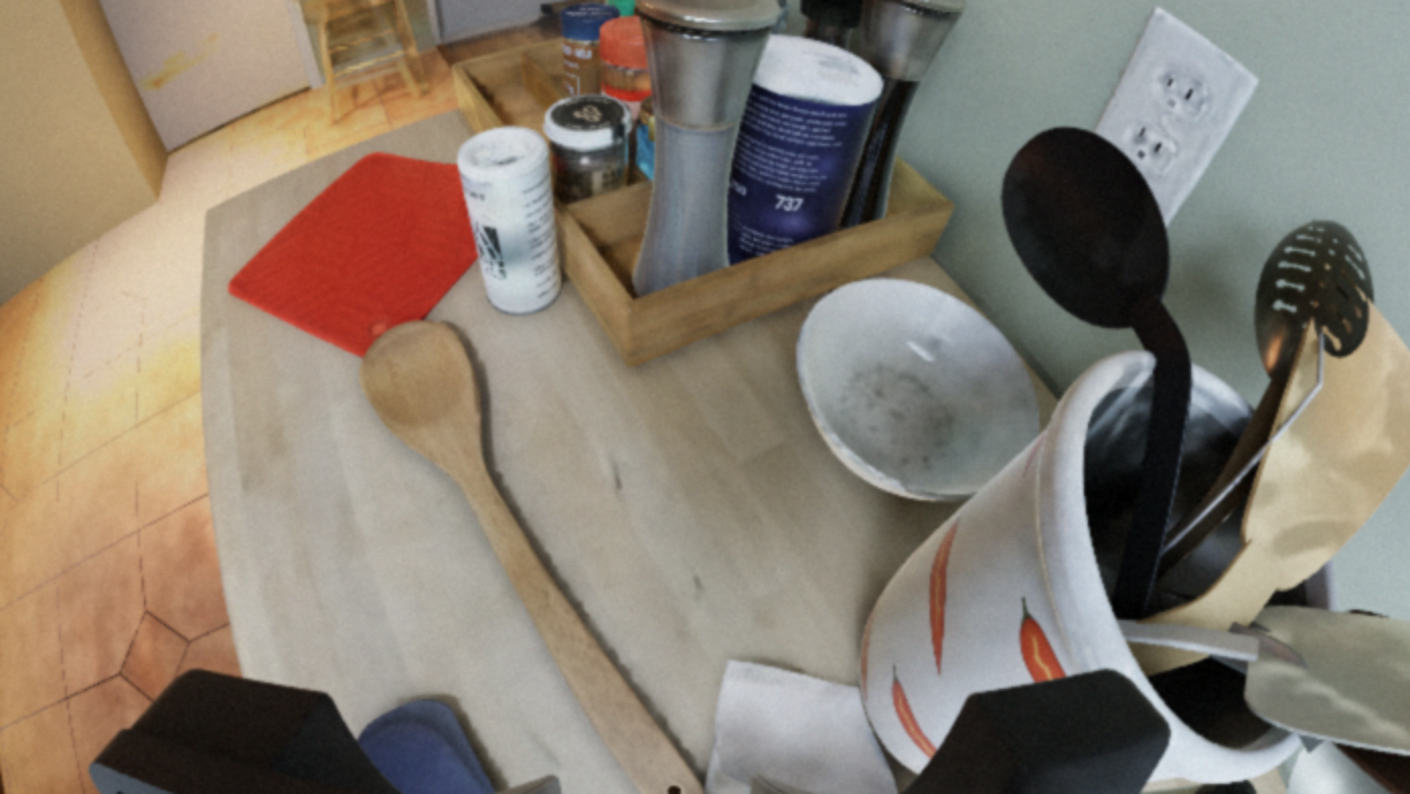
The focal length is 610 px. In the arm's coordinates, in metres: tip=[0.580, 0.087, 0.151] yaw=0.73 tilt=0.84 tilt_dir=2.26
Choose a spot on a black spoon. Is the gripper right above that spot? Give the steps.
Black spoon: pixel (1113, 262)
Where the gripper would land: (645, 779)
Gap right in the image ≈ 0.175 m
Gap up in the image ≈ 0.158 m
Image right, in the arm's axes = (cos(yaw), sin(yaw)) = (cos(0.73), sin(0.73)) = (0.745, 0.667)
Image up, in the arm's axes = (-sin(yaw), cos(yaw)) = (-0.667, 0.745)
Move = gap right · image right + gap up · image up = 0.175 · (0.745, 0.667) + 0.158 · (-0.667, 0.745) = (0.025, 0.234) m
Goal = tip + move = (0.580, 0.087) + (0.025, 0.234) = (0.605, 0.321) m
Length of the move = √(0.025² + 0.234²) = 0.235 m
Lined up (within 0.02 m)? 0.235 ≥ 0.02, so no
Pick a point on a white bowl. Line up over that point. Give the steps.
White bowl: pixel (926, 424)
Where the gripper would land: (645, 779)
Gap right in the image ≈ 0.169 m
Gap up in the image ≈ 0.187 m
Image right, in the arm's axes = (cos(yaw), sin(yaw)) = (cos(0.73), sin(0.73)) = (0.745, 0.667)
Image up, in the arm's axes = (-sin(yaw), cos(yaw)) = (-0.667, 0.745)
Move = gap right · image right + gap up · image up = 0.169 · (0.745, 0.667) + 0.187 · (-0.667, 0.745) = (0.001, 0.252) m
Goal = tip + move = (0.580, 0.087) + (0.001, 0.252) = (0.581, 0.339) m
Length of the move = √(0.001² + 0.252²) = 0.252 m
Lined up before moving (within 0.02 m)? 0.252 ≥ 0.02, so no
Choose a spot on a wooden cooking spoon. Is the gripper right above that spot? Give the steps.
Wooden cooking spoon: pixel (428, 418)
Where the gripper would land: (645, 779)
Gap right in the image ≈ -0.121 m
Gap up in the image ≈ 0.182 m
Image right, in the arm's axes = (cos(yaw), sin(yaw)) = (cos(0.73), sin(0.73)) = (0.745, 0.667)
Image up, in the arm's axes = (-sin(yaw), cos(yaw)) = (-0.667, 0.745)
Move = gap right · image right + gap up · image up = -0.121 · (0.745, 0.667) + 0.182 · (-0.667, 0.745) = (-0.212, 0.055) m
Goal = tip + move = (0.580, 0.087) + (-0.212, 0.055) = (0.368, 0.142) m
Length of the move = √((-0.212)² + 0.055²) = 0.219 m
Lined up (within 0.02 m)? 0.219 ≥ 0.02, so no
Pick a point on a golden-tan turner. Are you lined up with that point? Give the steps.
Golden-tan turner: pixel (1338, 436)
Where the gripper would land: (645, 779)
Gap right in the image ≈ 0.236 m
Gap up in the image ≈ 0.067 m
Image right, in the arm's axes = (cos(yaw), sin(yaw)) = (cos(0.73), sin(0.73)) = (0.745, 0.667)
Image up, in the arm's axes = (-sin(yaw), cos(yaw)) = (-0.667, 0.745)
Move = gap right · image right + gap up · image up = 0.236 · (0.745, 0.667) + 0.067 · (-0.667, 0.745) = (0.131, 0.207) m
Goal = tip + move = (0.580, 0.087) + (0.131, 0.207) = (0.711, 0.294) m
Length of the move = √(0.131² + 0.207²) = 0.245 m
Lined up (within 0.02 m)? 0.245 ≥ 0.02, so no
